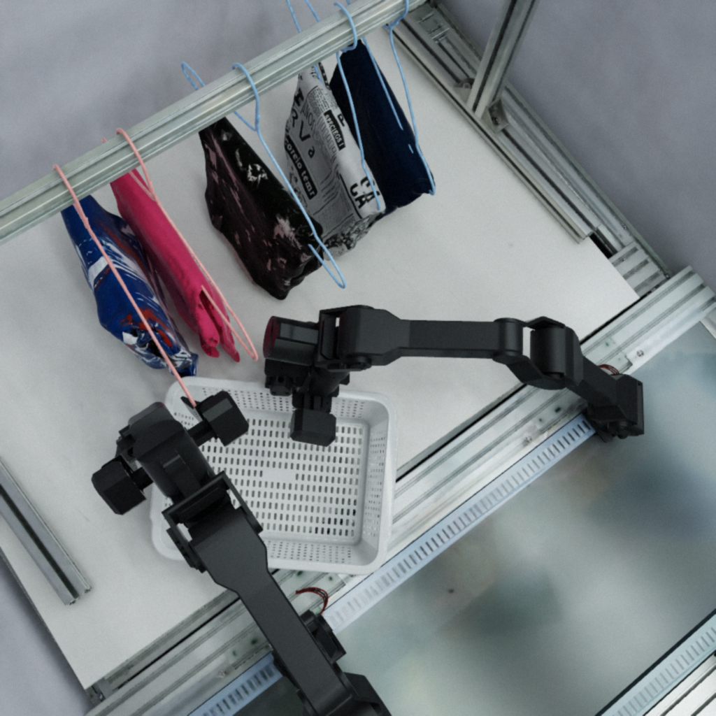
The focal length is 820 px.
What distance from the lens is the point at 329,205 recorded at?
131.7 cm

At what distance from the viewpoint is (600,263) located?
57.48 inches

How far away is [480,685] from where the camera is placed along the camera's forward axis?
1246 mm

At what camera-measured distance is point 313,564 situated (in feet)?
3.864

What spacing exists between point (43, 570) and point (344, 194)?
2.335 ft

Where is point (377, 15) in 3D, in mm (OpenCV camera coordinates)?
(24, -407, 971)

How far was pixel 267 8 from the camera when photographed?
1.358 meters

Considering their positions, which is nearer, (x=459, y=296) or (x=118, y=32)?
(x=118, y=32)

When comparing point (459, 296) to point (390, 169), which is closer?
point (390, 169)

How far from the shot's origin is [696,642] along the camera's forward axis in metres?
1.284

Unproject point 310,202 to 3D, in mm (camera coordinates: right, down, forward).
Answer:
(-80, -259, 1362)

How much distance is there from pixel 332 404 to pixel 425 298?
0.290 meters

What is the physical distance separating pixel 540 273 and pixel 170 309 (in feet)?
2.112

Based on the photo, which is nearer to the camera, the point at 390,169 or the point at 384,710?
the point at 384,710

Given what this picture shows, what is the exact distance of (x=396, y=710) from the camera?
1228 millimetres

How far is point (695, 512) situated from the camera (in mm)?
1344

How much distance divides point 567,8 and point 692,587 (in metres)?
0.963
